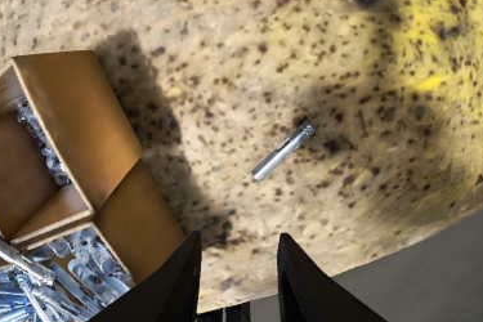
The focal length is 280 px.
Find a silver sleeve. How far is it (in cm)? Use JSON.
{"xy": [276, 156], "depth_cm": 24.8}
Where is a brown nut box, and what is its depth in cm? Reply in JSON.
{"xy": [16, 170], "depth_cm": 20.7}
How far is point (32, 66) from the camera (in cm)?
13.1
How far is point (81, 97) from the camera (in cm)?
17.8
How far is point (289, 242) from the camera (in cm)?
9.8
